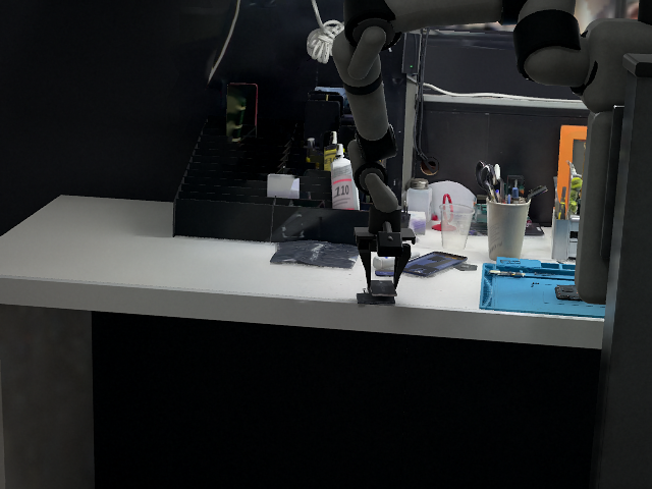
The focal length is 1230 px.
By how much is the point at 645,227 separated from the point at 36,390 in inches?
58.27

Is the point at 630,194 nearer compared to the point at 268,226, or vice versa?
the point at 630,194

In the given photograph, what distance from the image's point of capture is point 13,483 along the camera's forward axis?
2546mm

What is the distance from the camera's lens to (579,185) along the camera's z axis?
2.391m

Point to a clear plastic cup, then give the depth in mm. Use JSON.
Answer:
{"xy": [450, 235], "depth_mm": 2475}

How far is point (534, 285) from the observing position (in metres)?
2.259

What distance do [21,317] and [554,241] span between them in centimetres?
109.2

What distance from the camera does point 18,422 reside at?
2.550m

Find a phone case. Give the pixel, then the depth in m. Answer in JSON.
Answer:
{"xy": [237, 117], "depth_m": 2.660}

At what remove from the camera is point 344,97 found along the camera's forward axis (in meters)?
2.665

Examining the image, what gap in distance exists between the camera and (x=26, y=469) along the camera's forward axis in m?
2.611

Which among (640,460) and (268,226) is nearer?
(640,460)

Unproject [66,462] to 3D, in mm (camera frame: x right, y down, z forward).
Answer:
(-600, 503, 2847)

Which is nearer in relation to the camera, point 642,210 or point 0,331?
point 642,210

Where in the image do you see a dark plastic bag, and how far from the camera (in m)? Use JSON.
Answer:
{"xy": [301, 251], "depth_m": 2.398}

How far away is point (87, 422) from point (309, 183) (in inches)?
34.64

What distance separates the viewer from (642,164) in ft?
5.311

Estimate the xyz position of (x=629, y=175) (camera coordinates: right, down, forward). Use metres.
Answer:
(0.401, -0.091, 1.627)

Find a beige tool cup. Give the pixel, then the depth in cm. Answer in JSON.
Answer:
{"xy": [504, 217], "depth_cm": 238.0}

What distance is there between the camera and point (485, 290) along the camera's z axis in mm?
2212

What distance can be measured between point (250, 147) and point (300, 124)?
0.135m
